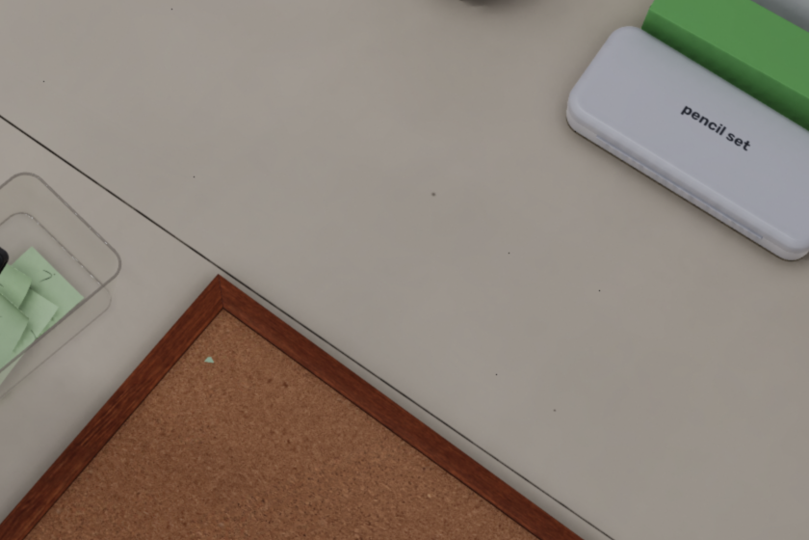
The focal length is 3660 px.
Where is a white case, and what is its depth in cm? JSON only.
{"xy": [618, 116], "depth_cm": 258.6}
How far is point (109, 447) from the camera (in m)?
2.425
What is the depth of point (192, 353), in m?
2.468
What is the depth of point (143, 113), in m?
2.566
